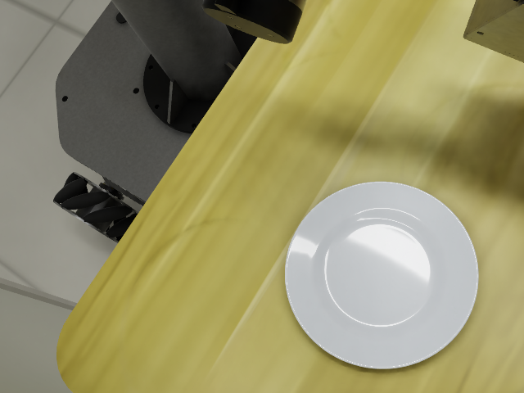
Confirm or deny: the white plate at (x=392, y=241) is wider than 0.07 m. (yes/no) yes
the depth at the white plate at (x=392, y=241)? 0.467 m
